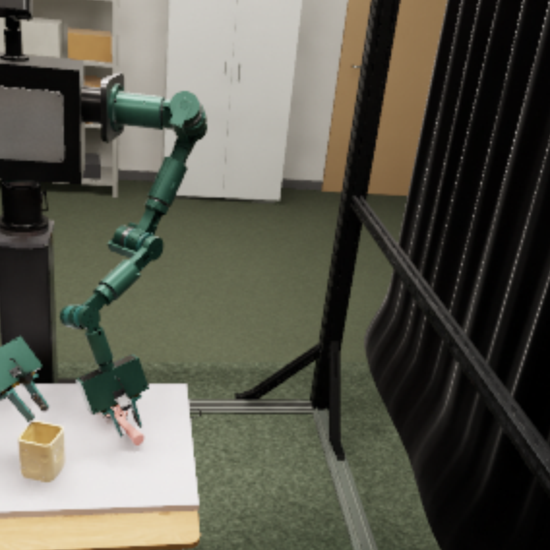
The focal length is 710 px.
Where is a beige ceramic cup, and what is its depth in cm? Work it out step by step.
Pixel: (45, 442)
Opposite edges: (41, 422), (41, 481)
Size in pixels = 481 - 422 = 59 px
Physical size ≈ 13.4 cm
Distance = focal length * physical size / size in pixels = 710 * 13.4 / 59 = 161.3 cm
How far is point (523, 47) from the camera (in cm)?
224.0
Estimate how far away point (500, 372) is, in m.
2.24
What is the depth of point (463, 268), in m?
2.62
